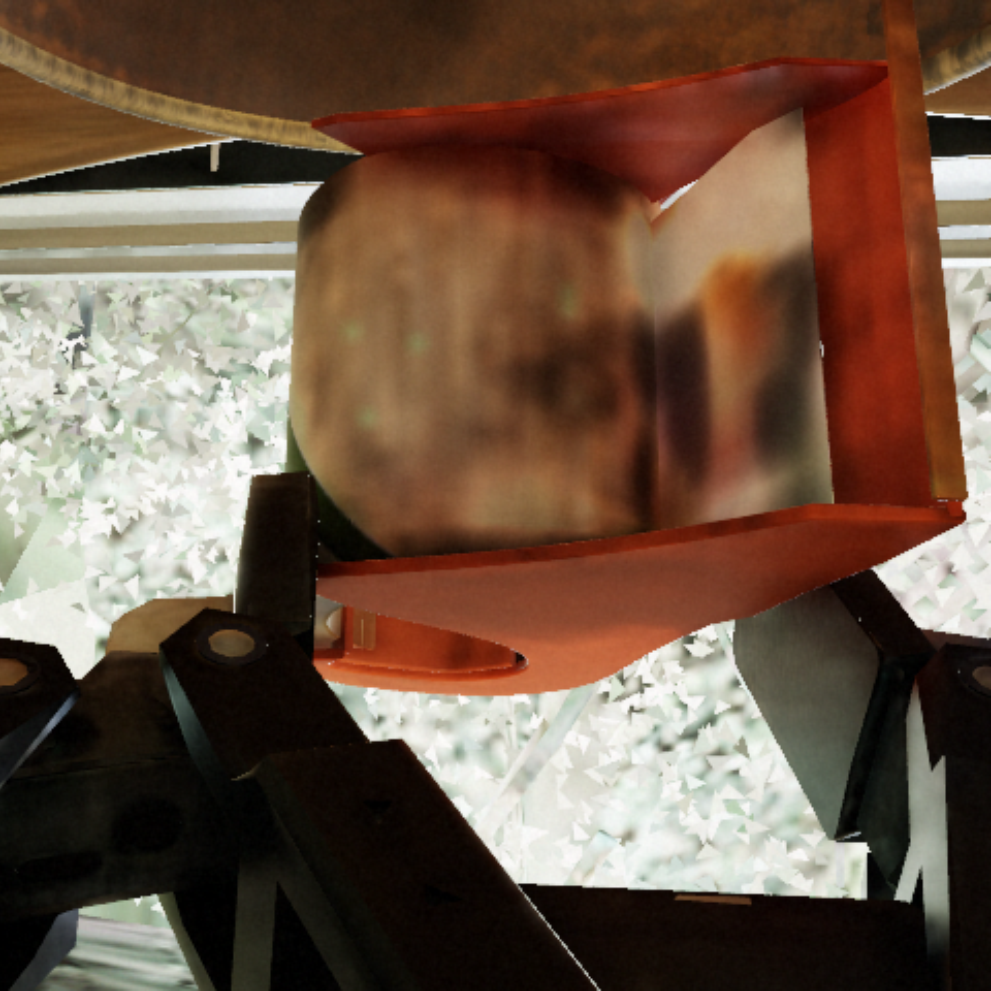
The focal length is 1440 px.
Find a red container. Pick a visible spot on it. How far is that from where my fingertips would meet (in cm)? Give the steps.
Where the fingertips would meet: at (521, 546), depth ~ 17.2 cm
Red container: at (539, 500), depth ~ 15.8 cm
Forward = object depth - fingertip depth = 15.8 - 17.2 = -1.4 cm
Right of the fingertips ~ 0.0 cm
Down from the fingertips ~ -0.6 cm
Distance = sqrt(forward**2 + right**2 + down**2) = sqrt((-1.4)**2 + 0.0**2 + (-0.6)**2) = 1.5 cm
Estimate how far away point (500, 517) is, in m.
0.157
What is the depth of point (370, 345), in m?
0.169
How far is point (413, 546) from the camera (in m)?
0.158
